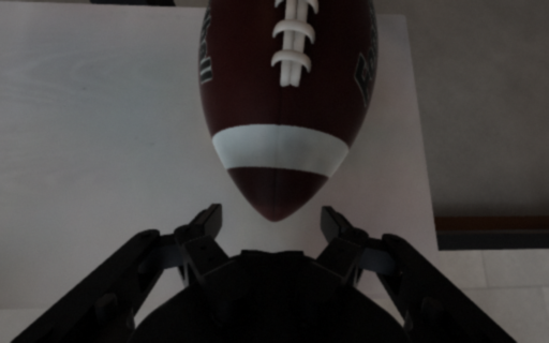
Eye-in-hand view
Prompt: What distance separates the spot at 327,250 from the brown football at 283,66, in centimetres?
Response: 8.9 cm

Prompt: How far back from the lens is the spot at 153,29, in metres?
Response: 0.245 m

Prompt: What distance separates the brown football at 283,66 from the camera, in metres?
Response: 0.083 m

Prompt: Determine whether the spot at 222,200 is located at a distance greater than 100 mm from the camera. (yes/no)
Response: yes

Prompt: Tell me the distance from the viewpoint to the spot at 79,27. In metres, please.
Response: 0.241 m

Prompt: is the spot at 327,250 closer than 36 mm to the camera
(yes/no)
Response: no

